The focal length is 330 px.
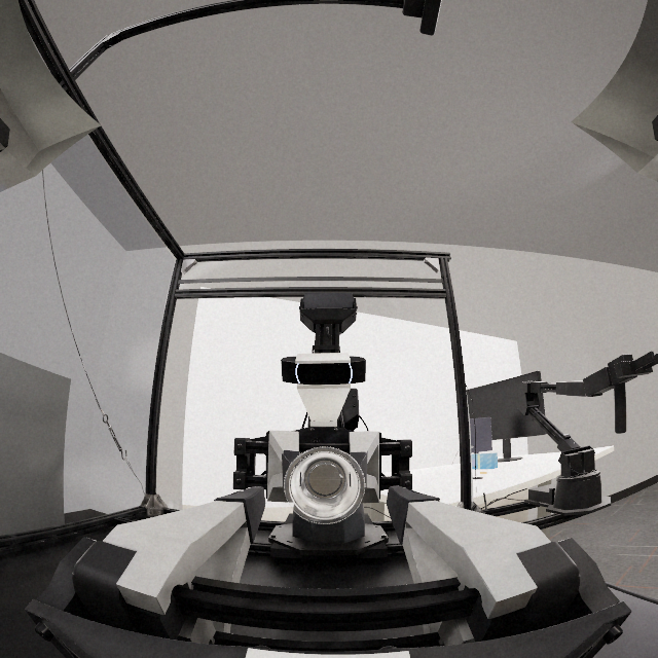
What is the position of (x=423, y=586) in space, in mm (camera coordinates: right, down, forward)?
(24, 66, 64)

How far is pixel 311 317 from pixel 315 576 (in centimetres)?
41.5

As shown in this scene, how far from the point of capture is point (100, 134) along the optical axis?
40.7 centimetres

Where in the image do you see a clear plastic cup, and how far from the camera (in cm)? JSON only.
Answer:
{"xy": [325, 464], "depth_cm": 19.8}

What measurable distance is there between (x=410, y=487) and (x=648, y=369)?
50.7 centimetres

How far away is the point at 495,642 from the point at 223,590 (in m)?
0.066

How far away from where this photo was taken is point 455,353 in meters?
0.735

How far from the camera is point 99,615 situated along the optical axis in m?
0.047

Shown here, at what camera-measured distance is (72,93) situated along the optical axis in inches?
12.11

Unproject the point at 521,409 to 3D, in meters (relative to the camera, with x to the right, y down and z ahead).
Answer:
(0.499, 0.209, 0.733)

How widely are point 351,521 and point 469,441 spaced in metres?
0.346

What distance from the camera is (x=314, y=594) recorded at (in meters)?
0.063

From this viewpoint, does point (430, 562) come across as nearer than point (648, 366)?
Yes

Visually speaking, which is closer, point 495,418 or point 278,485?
point 278,485

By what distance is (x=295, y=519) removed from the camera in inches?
19.34

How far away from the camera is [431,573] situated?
0.298ft

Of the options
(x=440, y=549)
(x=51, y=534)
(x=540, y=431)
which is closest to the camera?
(x=440, y=549)

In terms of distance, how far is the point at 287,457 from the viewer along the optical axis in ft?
0.676
